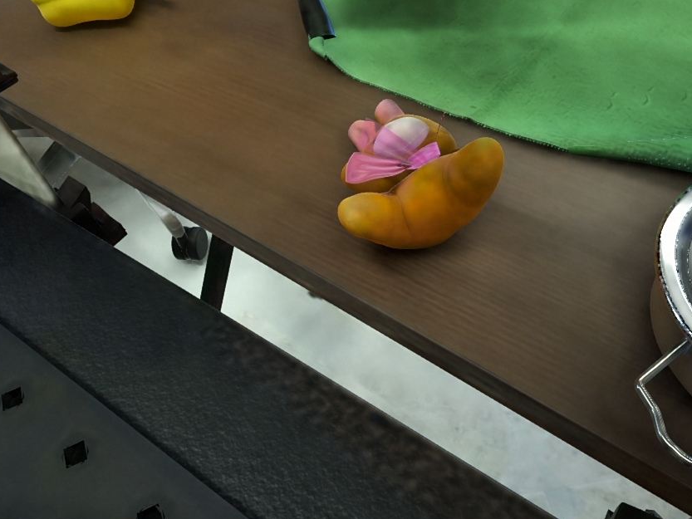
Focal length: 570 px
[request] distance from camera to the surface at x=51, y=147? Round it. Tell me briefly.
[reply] Around 1.16 m.
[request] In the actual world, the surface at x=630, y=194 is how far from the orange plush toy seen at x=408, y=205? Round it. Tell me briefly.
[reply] I get 0.09 m.
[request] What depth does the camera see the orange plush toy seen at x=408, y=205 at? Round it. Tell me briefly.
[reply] Roughly 0.20 m.
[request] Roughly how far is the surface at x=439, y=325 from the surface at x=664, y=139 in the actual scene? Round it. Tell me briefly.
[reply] About 0.12 m, straight-line.
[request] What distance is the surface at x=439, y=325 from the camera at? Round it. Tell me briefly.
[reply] The camera is 0.20 m from the surface at x=439, y=325.
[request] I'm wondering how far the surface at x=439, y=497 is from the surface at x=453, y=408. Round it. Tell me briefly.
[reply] They're about 0.83 m apart.
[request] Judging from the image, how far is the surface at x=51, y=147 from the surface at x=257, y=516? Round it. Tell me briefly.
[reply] ~1.22 m
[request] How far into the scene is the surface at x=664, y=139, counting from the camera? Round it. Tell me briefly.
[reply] The surface at x=664, y=139 sits about 0.23 m away.
